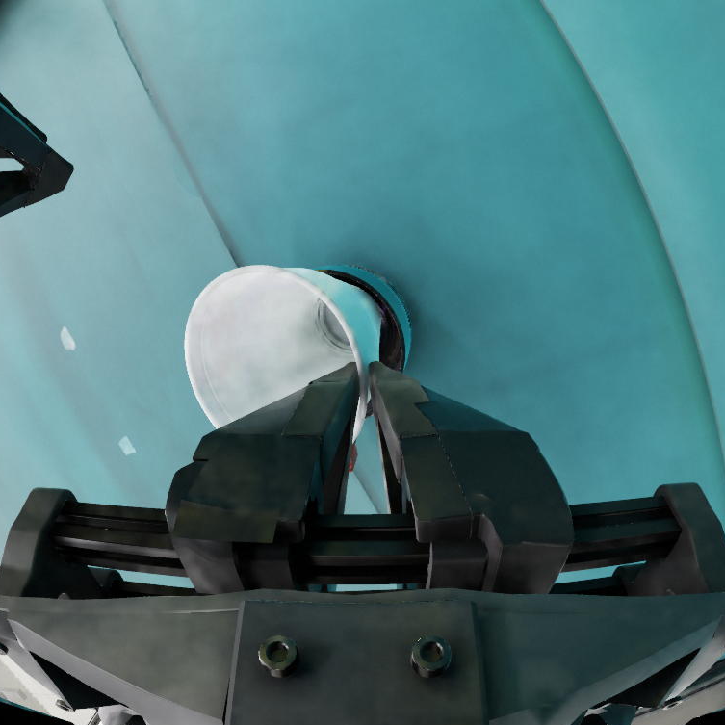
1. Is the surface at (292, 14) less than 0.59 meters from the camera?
Yes.
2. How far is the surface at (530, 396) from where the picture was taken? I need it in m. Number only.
0.275
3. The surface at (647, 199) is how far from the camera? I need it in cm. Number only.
23.2
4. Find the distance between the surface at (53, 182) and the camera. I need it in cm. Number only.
15.7
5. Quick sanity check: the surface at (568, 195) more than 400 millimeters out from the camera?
No.
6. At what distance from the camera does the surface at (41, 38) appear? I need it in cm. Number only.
26.4
